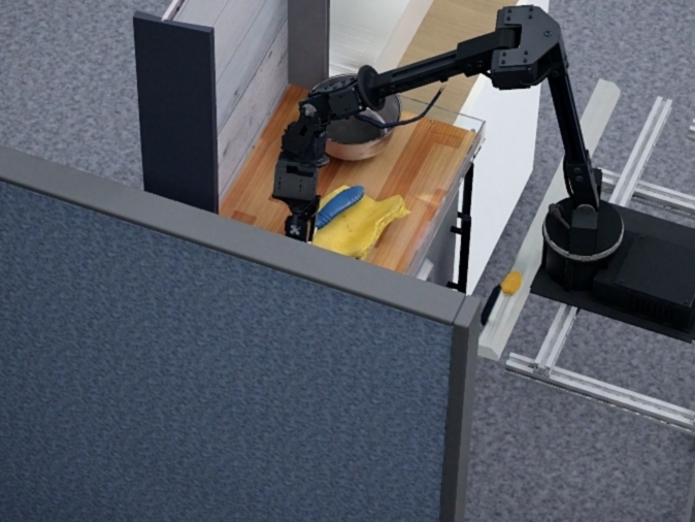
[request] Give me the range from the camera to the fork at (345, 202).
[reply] 332 centimetres
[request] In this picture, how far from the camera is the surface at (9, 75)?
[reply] 431 centimetres
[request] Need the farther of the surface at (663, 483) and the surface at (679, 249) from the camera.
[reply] the surface at (663, 483)
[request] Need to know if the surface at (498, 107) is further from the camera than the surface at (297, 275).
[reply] yes
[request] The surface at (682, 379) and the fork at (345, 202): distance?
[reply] 82 centimetres
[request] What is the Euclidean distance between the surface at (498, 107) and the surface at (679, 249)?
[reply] 59 centimetres
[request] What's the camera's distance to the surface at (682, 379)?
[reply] 395 centimetres
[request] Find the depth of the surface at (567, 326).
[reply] 323 centimetres
